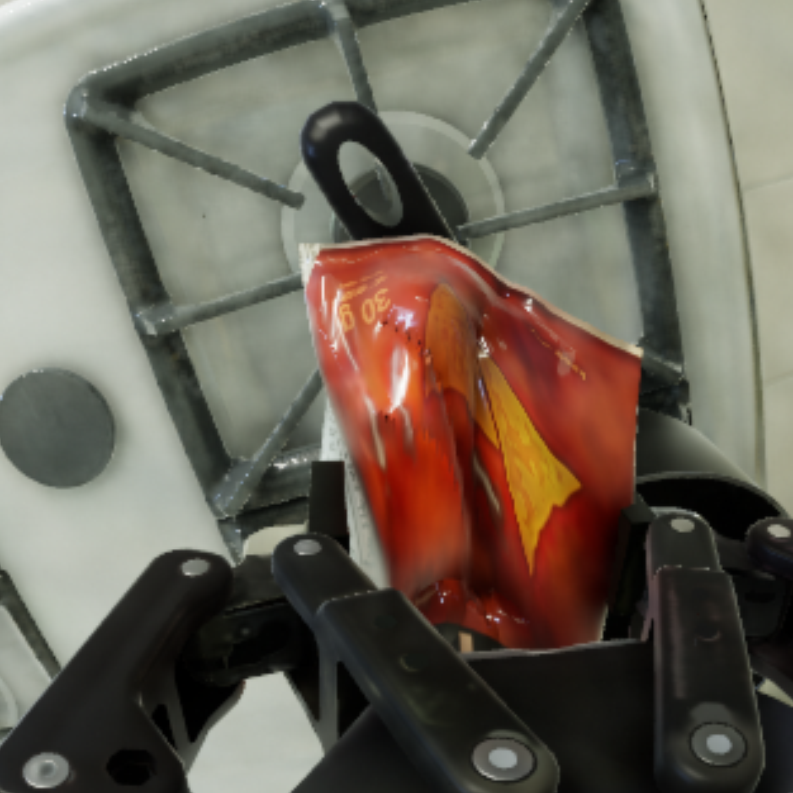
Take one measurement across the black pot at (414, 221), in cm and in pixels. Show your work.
Physical size ≈ 2.5 cm
Opposite edges: (332, 210), (410, 161)
Apparent size = √((410 - 332)² + (210 - 161)²) = 92 px
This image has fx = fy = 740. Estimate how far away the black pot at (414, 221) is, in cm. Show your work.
Depth = focal length · physical size / apparent size = 740 · 2.5 / 92 = 20.1 cm
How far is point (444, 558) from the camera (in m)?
0.139
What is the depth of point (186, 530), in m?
0.386
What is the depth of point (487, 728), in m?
0.071
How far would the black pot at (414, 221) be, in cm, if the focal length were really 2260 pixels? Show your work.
Depth = focal length · physical size / apparent size = 2260 · 2.5 / 92 = 61.4 cm
